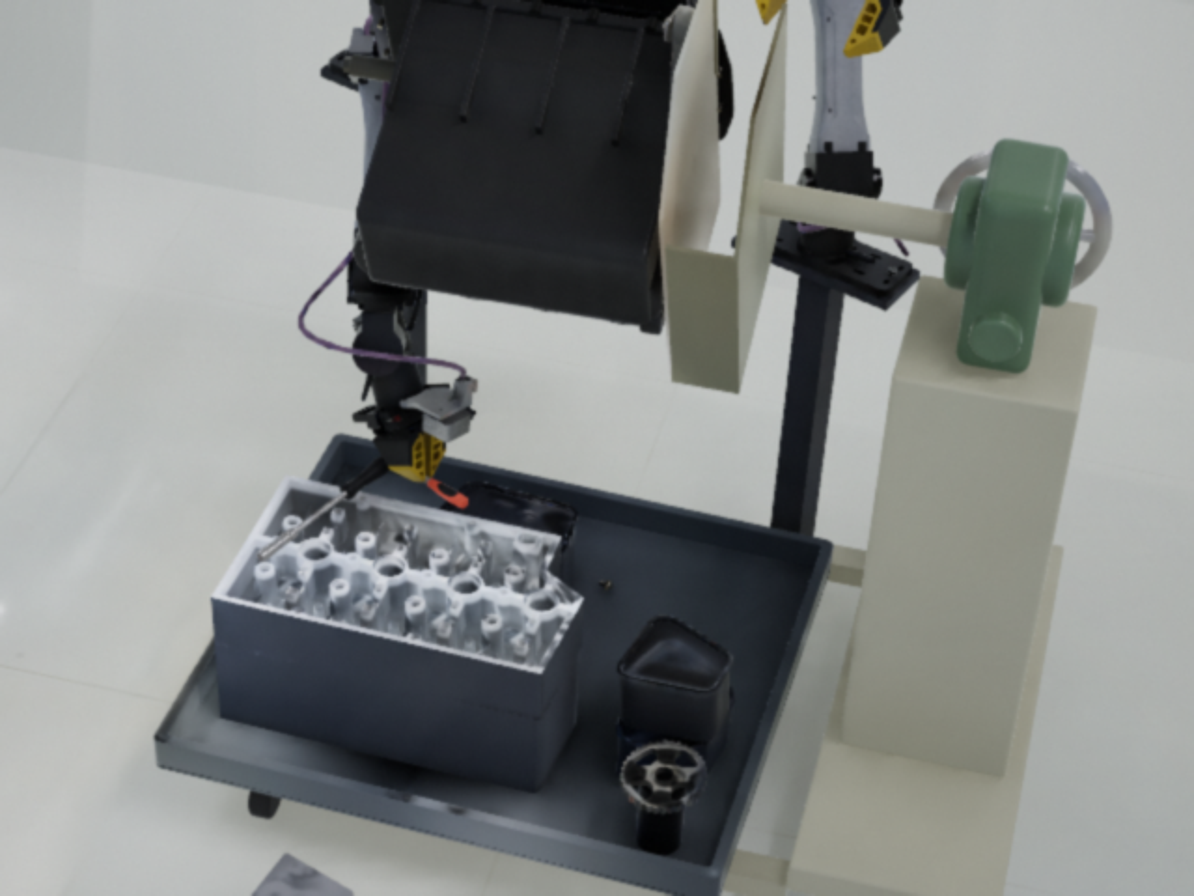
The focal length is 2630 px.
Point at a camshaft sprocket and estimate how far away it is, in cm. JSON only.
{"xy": [681, 781], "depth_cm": 284.0}
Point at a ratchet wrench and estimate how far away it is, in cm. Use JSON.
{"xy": [377, 465], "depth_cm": 301.3}
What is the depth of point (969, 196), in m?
2.589
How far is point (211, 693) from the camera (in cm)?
305.9
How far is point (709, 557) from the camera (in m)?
3.283
